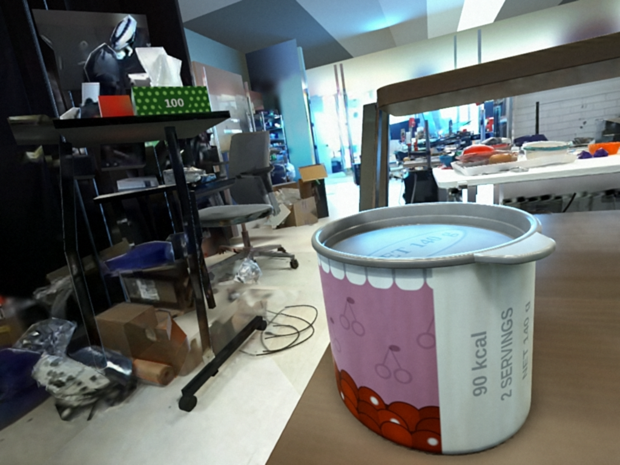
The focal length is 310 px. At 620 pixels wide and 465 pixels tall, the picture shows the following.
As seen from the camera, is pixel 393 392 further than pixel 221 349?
No

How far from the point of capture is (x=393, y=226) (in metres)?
0.129

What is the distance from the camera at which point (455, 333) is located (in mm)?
73

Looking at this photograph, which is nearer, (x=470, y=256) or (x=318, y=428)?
(x=470, y=256)

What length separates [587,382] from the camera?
9.8cm

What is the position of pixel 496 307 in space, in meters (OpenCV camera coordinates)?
(0.044, 0.017, 0.072)

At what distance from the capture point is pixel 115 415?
1.085m

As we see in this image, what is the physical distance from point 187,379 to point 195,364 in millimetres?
89

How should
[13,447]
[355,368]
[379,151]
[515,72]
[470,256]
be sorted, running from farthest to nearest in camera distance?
[13,447] > [379,151] > [515,72] > [355,368] > [470,256]

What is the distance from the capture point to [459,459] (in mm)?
81

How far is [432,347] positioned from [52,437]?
145.5cm

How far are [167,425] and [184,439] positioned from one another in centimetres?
10.1

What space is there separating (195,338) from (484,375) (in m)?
1.616

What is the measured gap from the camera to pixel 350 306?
0.274 feet

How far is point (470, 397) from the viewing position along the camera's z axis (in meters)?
0.077

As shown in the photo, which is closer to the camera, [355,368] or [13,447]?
[355,368]

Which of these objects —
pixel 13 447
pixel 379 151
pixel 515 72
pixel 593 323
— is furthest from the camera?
pixel 13 447

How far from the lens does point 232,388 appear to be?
3.706ft

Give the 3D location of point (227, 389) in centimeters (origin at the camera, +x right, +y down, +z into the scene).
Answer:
(-30.0, 57.2, 113.0)

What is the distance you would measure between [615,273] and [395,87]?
188mm

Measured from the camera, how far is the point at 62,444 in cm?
99.5

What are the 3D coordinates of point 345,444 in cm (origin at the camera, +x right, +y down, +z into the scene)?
(1.0, 6.2, 9.0)

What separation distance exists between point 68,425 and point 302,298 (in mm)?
1080
